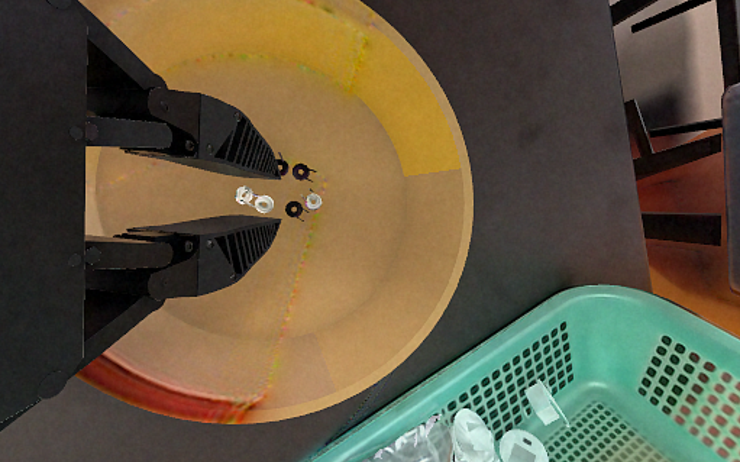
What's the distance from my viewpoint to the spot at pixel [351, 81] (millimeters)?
198 mm
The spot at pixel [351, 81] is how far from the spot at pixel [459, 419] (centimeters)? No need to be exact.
24 cm
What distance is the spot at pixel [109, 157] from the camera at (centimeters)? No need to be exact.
17 cm
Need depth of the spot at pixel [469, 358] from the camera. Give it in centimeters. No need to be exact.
25 cm
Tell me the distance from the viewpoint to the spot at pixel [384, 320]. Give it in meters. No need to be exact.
0.20 m
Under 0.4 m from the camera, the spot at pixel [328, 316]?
Yes
